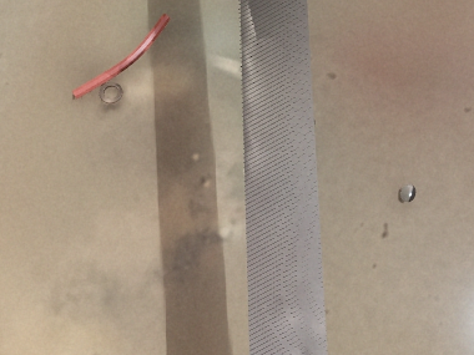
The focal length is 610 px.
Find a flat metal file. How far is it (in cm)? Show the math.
Location: (270, 40)
Opposite edges: (244, 204), (319, 202)
Span in pixels = sqrt((319 - 244)^2 + (204 - 202)^2) = 75 px
Real span: about 2.2 cm
Distance from the camera = focal length * real span / span in pixels = 610 * 2.2 / 75 = 17.9 cm
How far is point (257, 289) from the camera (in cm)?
17.8
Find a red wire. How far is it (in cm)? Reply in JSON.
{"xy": [147, 44], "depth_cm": 26.3}
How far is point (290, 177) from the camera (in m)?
0.182
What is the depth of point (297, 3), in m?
0.188
